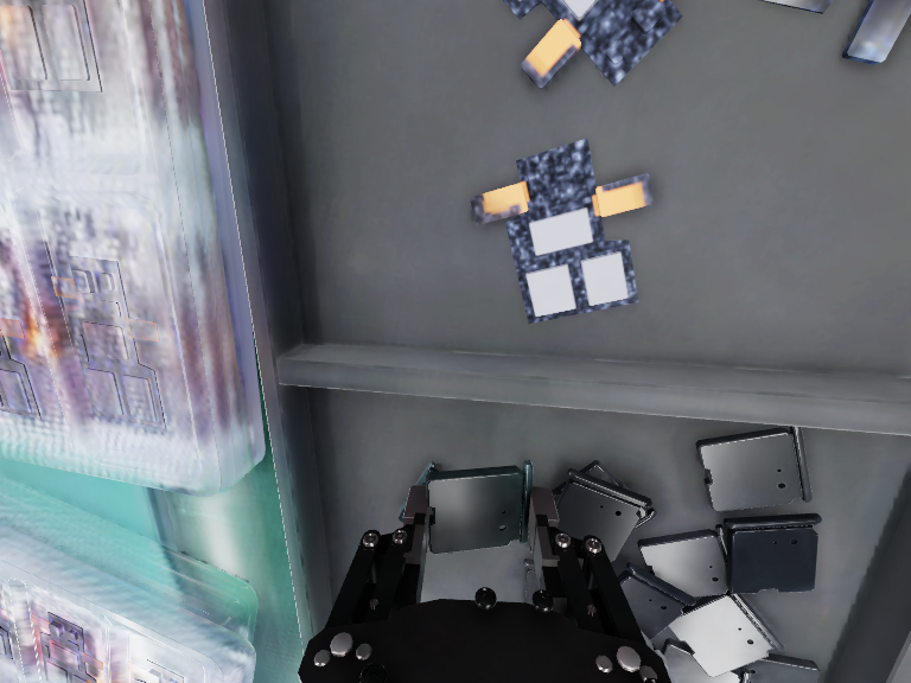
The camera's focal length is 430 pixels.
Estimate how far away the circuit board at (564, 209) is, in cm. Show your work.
Real size ≈ 7.0 cm
Edge pixels: (550, 149), (590, 311)
Size in pixels = √((590 − 550)² + (311 − 149)²) = 167 px
Depth = focal length × real size / size in pixels = 430 × 7.0 / 167 = 18.0 cm
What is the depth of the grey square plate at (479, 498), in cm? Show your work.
Real size ≈ 3.8 cm
Edge pixels: (433, 512), (529, 501)
Size in pixels = √((529 − 433)² + (512 − 501)²) = 97 px
Depth = focal length × real size / size in pixels = 430 × 3.8 / 97 = 16.8 cm
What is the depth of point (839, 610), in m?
0.210
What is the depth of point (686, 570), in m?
0.217
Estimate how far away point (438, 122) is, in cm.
17.9
